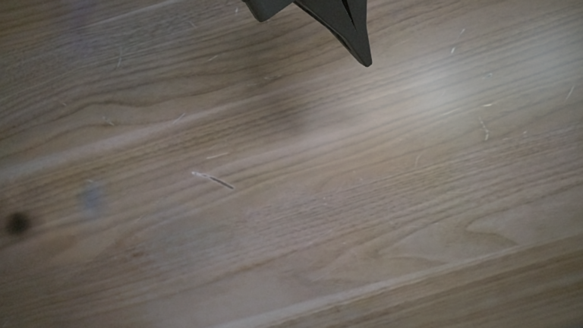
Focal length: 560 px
### Camera distance of the spot at pixel (43, 209)?
0.478 meters.

### How far away does the spot at pixel (329, 285) sit from the point where this was shot?
0.443 meters.

### i need the depth for the spot at pixel (527, 76)
0.449 meters.

### Depth of the spot at pixel (67, 13) from the viewer?
0.501 meters.

### how far is the spot at pixel (527, 76) from the spot at pixel (223, 127) in real life
0.252 meters.

### In this picture, how far from the camera is the spot at pixel (223, 127)?
0.471 meters.

### Looking at this photo, what's the depth of the spot at pixel (124, 170)?
0.475 meters.

